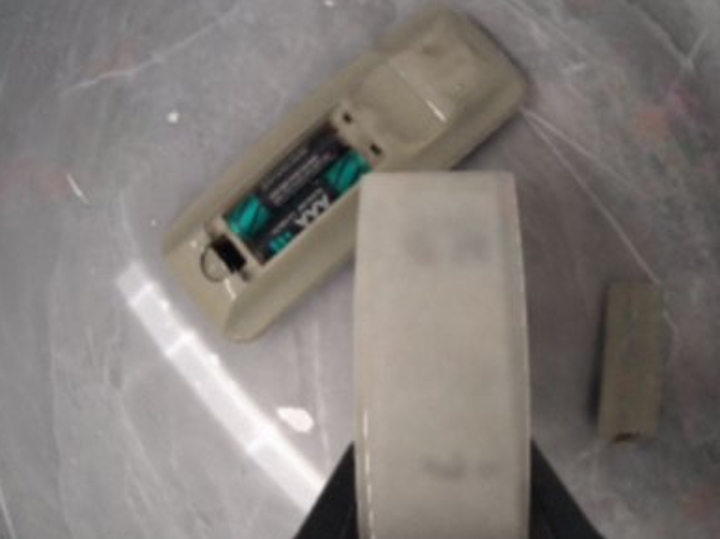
Which is at less depth: the stapler at column 419, row 381 or the point at column 261, row 103?
a) the stapler at column 419, row 381
b) the point at column 261, row 103
a) the stapler at column 419, row 381
Which is at less depth: the point at column 121, row 506 or the point at column 226, row 184?
a) the point at column 121, row 506
b) the point at column 226, row 184
b) the point at column 226, row 184
How far does the point at column 559, row 205 sit from the stapler at column 419, row 381?
a) 38 mm
b) 55 mm
c) 115 mm
d) 79 mm
c) 115 mm
Quick one: depth of the point at column 559, row 205?
a) 71 mm
b) 106 mm
c) 157 mm
c) 157 mm
please estimate depth for the point at column 248, row 158
a) 60 mm
b) 37 mm
c) 95 mm
d) 152 mm
d) 152 mm
please estimate depth for the point at column 689, row 108
a) 232 mm
b) 151 mm
c) 354 mm
b) 151 mm
